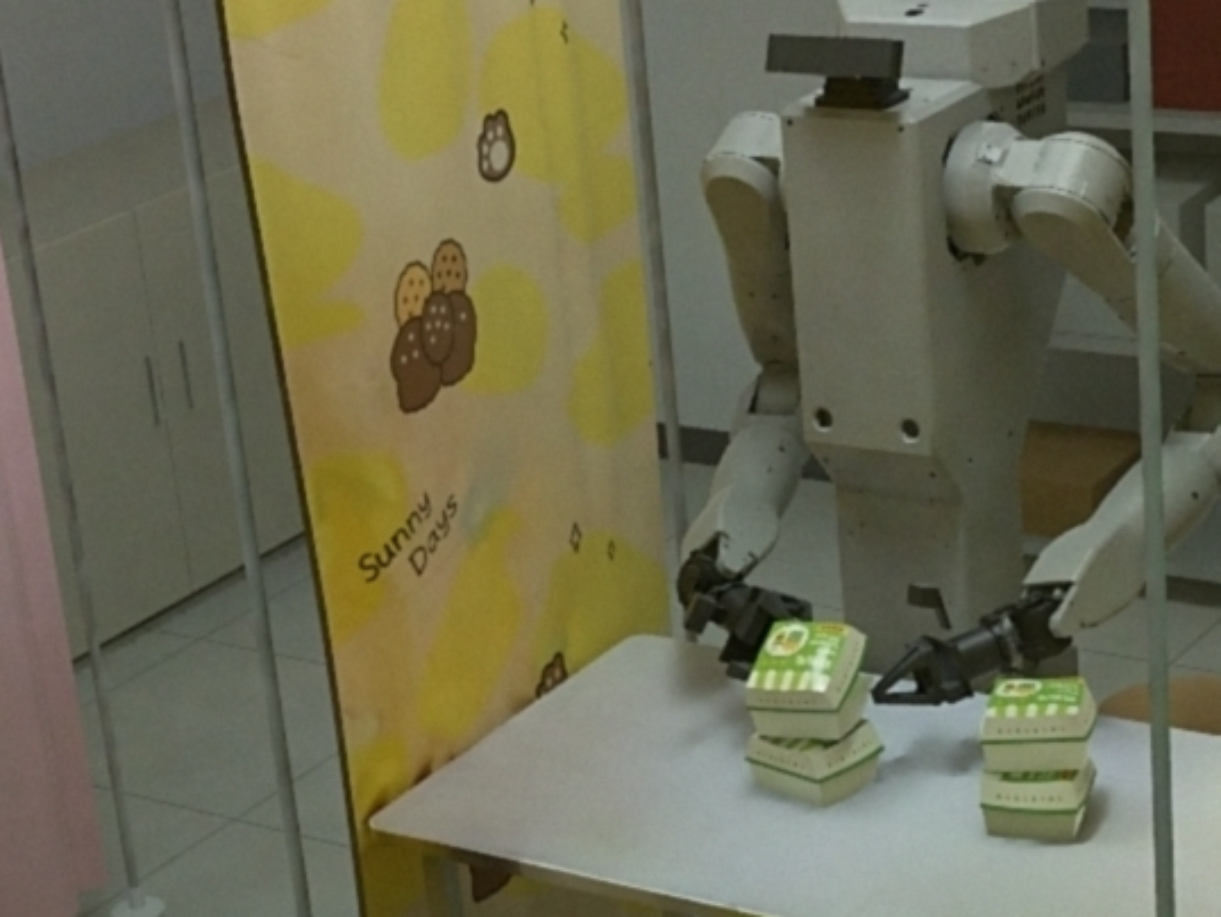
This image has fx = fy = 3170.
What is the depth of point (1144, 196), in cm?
277.6
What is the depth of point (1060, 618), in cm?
369.6
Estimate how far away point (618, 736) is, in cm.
391.4
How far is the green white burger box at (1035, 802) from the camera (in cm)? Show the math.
Real size ≈ 11.5 cm
Edge pixels: (982, 808), (1086, 797)
Size in pixels = √((1086 − 982)² + (808 − 797)²) = 105 px
Depth = focal length × real size / size in pixels = 3170 × 11.5 / 105 = 347.2 cm
